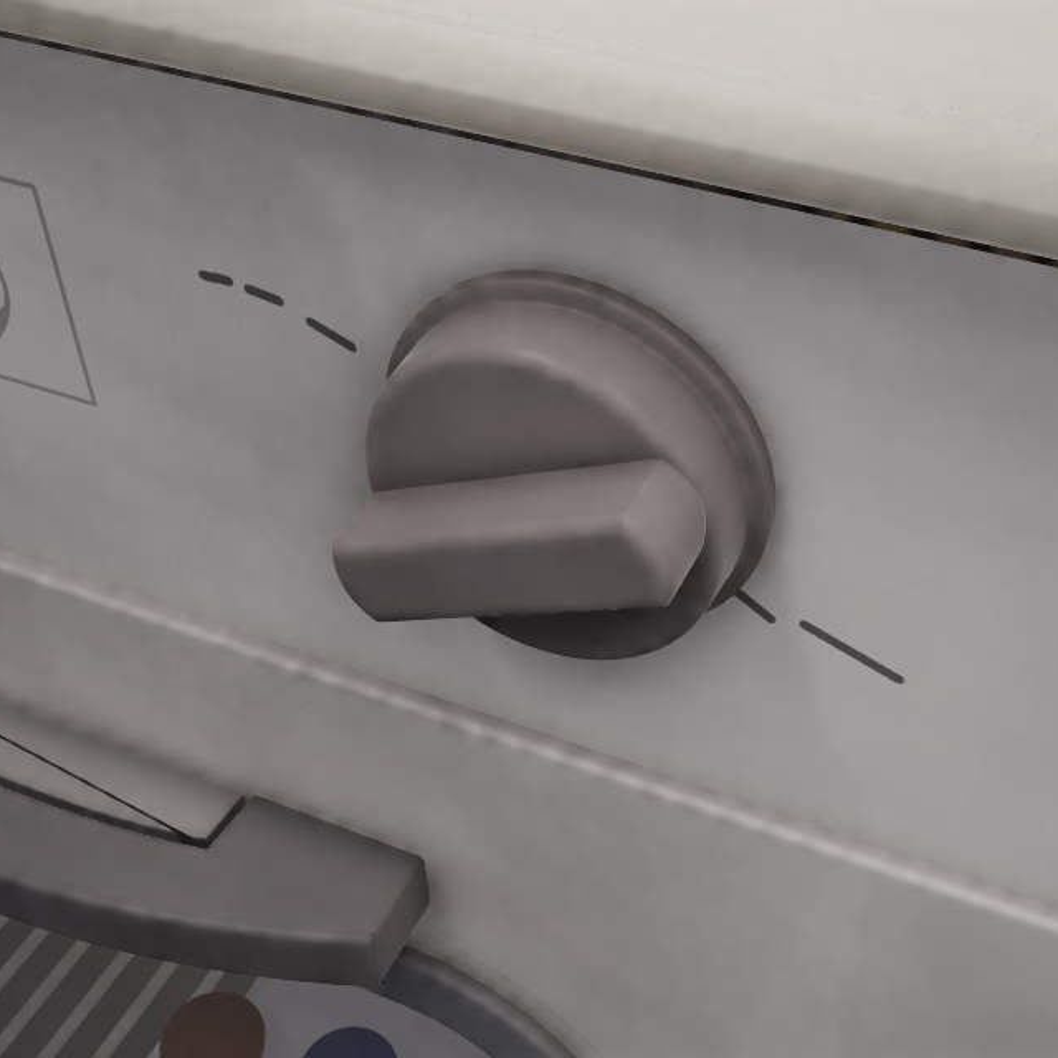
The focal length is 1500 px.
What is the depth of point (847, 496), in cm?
14.8
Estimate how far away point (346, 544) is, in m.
0.151
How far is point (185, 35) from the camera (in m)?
0.132
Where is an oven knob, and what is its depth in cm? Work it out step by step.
Pixel: (483, 457)
Edges: (367, 428), (775, 504)
Apparent span = sqrt((775 - 367)**2 + (504 - 428)**2) = 415 px
Real span ~ 4.2 cm
Depth = focal length * real span / apparent span = 1500 * 4.2 / 415 = 15.2 cm
